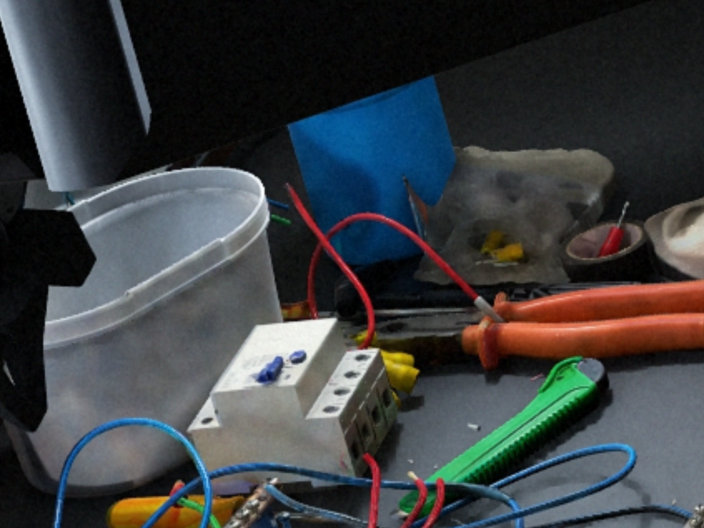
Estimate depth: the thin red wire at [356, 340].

2.1 meters or so.

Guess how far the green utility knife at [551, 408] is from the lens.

Somewhere near 2.0 meters.

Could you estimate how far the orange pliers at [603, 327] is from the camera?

Roughly 2.1 meters from the viewpoint.

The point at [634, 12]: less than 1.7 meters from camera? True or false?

False.

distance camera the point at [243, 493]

It's roughly 2.1 meters from the lens.

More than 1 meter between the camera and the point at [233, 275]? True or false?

True.

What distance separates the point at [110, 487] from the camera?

Close to 2.1 meters.

